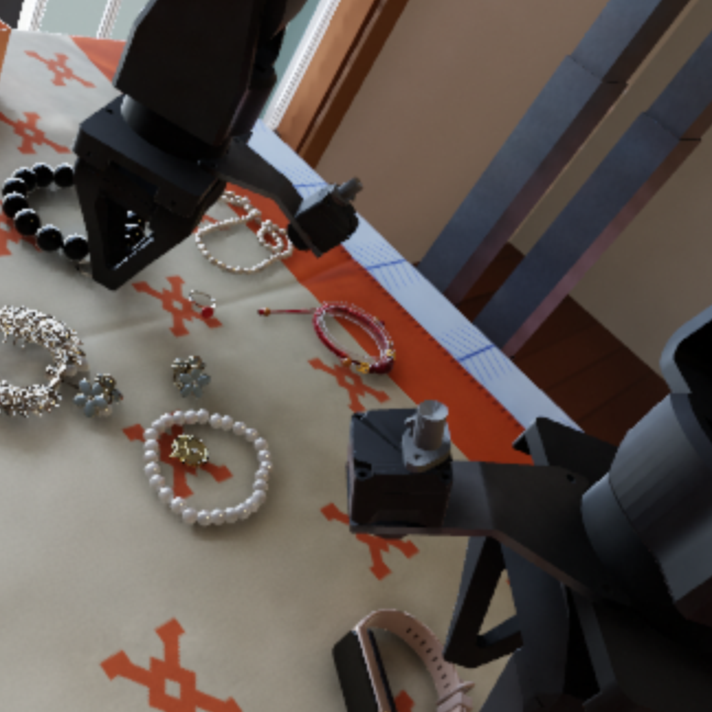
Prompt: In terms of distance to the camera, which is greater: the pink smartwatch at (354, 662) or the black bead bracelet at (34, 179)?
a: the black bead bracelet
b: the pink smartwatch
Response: a

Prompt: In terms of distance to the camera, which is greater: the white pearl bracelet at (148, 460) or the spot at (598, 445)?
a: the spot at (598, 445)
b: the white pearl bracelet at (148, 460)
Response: b

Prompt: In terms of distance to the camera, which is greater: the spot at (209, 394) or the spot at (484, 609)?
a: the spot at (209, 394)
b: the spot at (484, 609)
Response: a

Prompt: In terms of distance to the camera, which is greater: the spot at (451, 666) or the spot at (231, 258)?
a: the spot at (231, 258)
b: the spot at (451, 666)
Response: a

